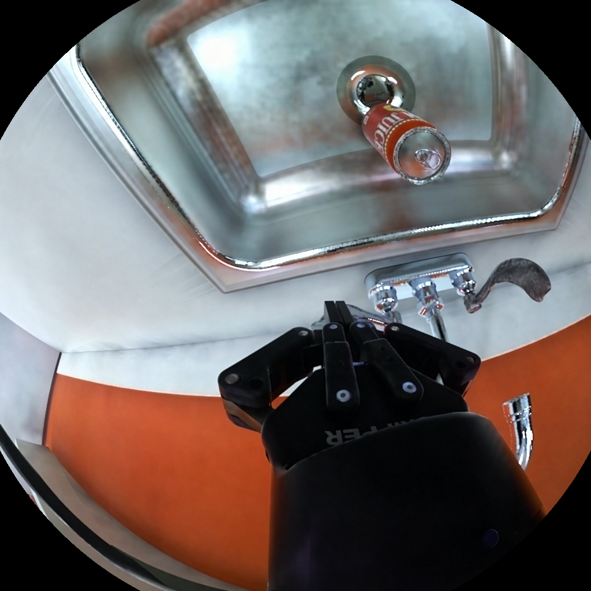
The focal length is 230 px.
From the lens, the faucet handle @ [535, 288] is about 107 mm away.
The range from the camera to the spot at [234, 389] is 83 mm.
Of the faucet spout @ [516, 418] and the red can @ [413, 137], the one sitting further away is the red can.
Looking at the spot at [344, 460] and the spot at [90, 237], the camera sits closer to the spot at [344, 460].
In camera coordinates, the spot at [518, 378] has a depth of 206 mm.
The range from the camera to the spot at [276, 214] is 277 mm.
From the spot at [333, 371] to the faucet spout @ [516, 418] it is 122 mm.
